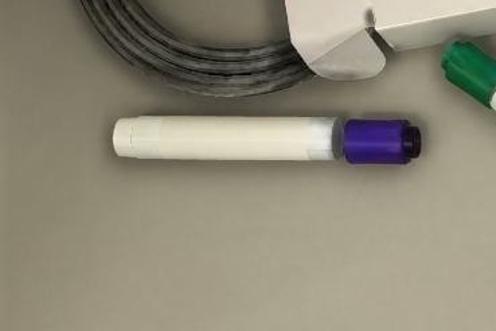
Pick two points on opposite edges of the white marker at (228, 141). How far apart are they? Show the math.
Real size ≈ 1.8 cm
Opposite edges: (228, 117), (228, 160)
Apparent size = 160 − 117 = 43 px
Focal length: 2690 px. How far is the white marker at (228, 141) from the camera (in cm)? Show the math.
Depth = focal length × real size / apparent size = 2690 × 1.8 / 43 = 112.6 cm
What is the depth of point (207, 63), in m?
1.141
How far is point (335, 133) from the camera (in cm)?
111.7
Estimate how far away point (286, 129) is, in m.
1.116
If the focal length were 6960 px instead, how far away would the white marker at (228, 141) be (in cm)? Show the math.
Depth = focal length × real size / apparent size = 6960 × 1.8 / 43 = 291.3 cm
